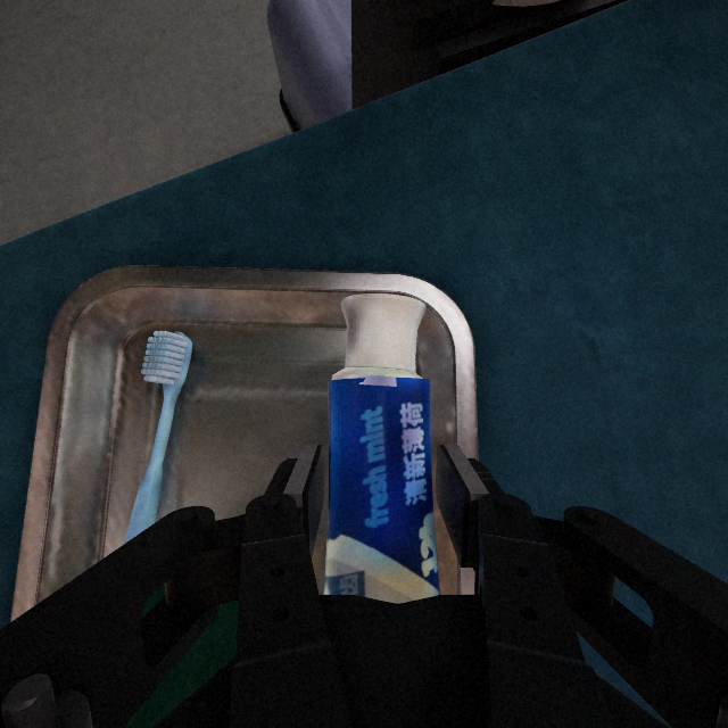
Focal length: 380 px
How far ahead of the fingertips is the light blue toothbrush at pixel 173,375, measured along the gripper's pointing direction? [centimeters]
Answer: Still 4.1 centimeters.
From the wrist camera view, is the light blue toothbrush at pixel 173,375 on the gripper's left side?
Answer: Yes.
